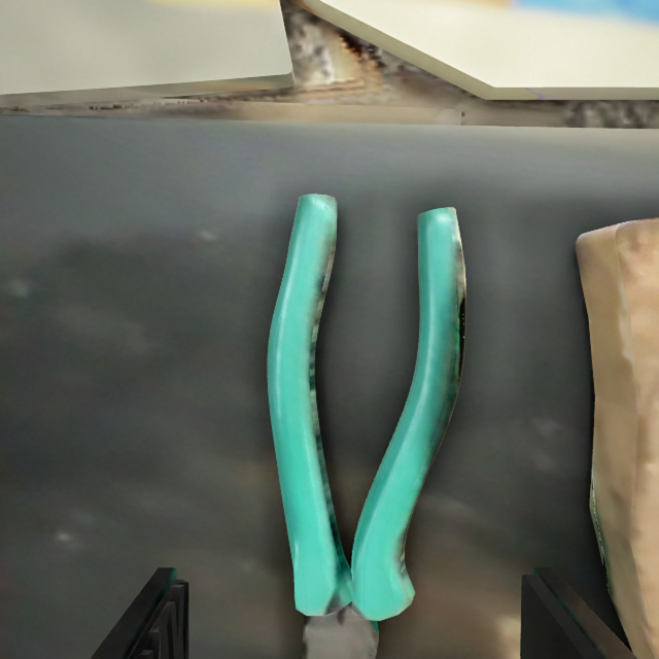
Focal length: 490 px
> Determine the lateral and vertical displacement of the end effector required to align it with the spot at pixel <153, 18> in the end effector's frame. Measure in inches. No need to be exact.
left by 2 inches; up by 6 inches
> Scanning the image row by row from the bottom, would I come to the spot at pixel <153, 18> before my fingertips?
no
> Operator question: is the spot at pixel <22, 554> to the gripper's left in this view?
yes
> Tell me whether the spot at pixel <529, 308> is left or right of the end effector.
right
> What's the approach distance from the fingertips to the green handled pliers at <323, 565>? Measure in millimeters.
34 millimeters
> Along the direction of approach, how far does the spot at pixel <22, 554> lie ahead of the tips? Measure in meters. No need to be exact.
0.05 meters
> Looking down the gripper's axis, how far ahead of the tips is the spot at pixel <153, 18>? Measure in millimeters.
52 millimeters
